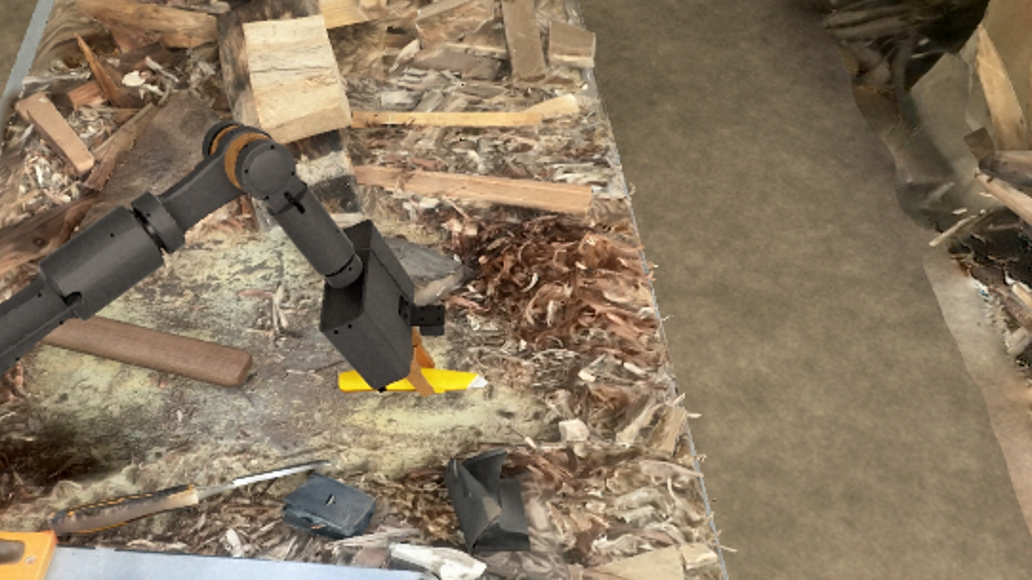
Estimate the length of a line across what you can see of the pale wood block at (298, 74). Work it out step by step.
Actual size ≈ 10.5 cm
Edge pixels: (252, 86), (337, 65)
Size in pixels = √((337 − 252)² + (86 − 65)²) = 88 px
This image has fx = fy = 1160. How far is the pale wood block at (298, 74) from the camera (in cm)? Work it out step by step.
Distance = focal length × actual size ÷ size in pixels = 1160 × 10.5 ÷ 88 = 138.4 cm
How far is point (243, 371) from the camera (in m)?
1.22
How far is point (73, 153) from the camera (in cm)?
141.3
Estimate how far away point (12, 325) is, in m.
0.96
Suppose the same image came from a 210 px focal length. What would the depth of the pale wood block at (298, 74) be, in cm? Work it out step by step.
Distance = focal length × actual size ÷ size in pixels = 210 × 10.5 ÷ 88 = 25.1 cm
